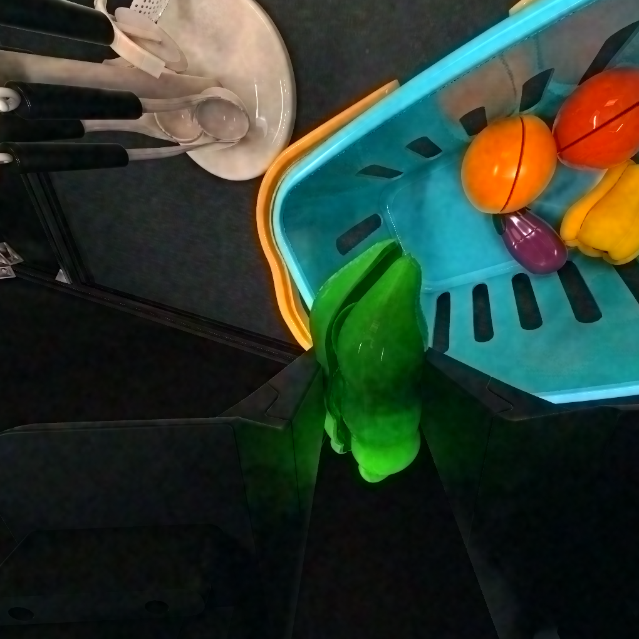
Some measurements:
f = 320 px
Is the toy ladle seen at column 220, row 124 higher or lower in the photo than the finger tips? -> In the photo, the toy ladle seen at column 220, row 124 appears higher than the finger tips.
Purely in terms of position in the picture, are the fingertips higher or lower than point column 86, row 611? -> In the picture, the fingertips appear higher than point column 86, row 611.
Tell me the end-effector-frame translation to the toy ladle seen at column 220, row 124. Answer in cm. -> The move that takes the tool tip to the toy ladle seen at column 220, row 124, in its own frame, is 10.1cm left, 10.2cm up and 21.1cm forward.
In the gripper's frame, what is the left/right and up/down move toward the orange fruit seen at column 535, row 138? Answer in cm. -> The in-plane displacement from the gripper axis to the orange fruit seen at column 535, row 138 amounts to 10.8cm right and 8.0cm up.
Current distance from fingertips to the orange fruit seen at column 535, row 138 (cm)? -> Measured at the fingertips, my distance to the orange fruit seen at column 535, row 138 is 17.6cm.
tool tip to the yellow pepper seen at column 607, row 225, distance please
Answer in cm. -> The yellow pepper seen at column 607, row 225 lies roughly 18.8cm from the fingertips.
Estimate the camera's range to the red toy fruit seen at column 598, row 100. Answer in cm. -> The depth of the red toy fruit seen at column 598, row 100 is 17.4cm.
